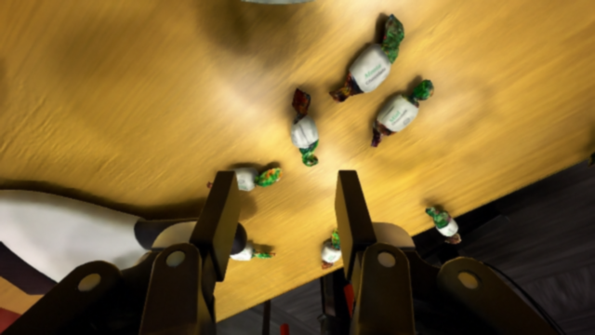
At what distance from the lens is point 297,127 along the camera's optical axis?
18.4cm

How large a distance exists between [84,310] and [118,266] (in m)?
0.262

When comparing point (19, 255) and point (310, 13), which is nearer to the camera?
point (310, 13)

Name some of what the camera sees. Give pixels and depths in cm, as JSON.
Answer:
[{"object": "sweet", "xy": [300, 140], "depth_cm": 18.8}]

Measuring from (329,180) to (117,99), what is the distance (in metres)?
0.174

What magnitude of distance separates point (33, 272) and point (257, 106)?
0.968 ft

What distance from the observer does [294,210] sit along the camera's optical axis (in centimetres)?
25.7

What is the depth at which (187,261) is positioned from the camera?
69 mm

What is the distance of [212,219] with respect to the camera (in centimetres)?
8.5

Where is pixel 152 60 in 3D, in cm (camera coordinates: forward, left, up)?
(17.4, 9.5, 7.0)

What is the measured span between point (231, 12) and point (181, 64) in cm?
4.8

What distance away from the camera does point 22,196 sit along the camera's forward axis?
0.747 feet

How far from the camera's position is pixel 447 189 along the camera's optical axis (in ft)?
0.783

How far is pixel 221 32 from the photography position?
0.537 feet

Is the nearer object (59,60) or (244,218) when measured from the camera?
(59,60)

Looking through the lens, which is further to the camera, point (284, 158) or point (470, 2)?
point (284, 158)

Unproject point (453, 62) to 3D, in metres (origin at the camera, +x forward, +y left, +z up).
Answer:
(0.173, -0.101, 0.068)

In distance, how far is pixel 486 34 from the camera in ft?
0.535
